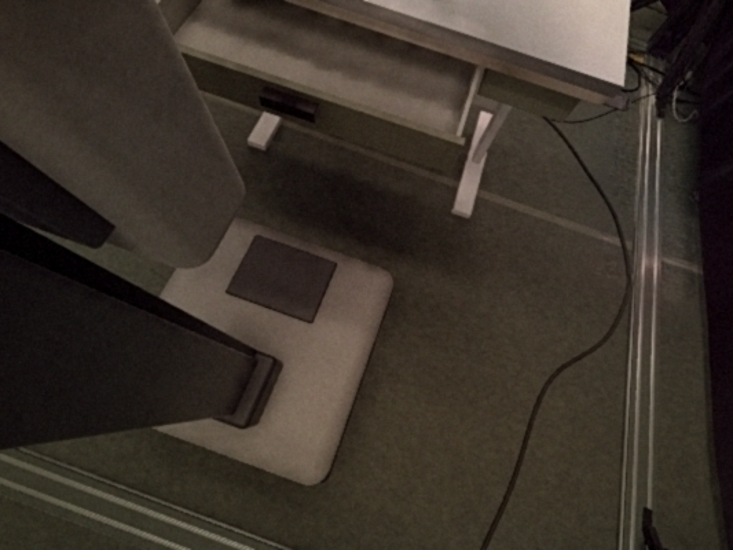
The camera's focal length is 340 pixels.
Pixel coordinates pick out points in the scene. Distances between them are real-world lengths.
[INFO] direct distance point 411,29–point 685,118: 148.7 centimeters
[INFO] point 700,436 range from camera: 88.4 centimeters
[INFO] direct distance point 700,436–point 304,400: 106.9 centimeters
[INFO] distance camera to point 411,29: 44.3 centimeters
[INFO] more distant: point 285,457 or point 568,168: Point 568,168
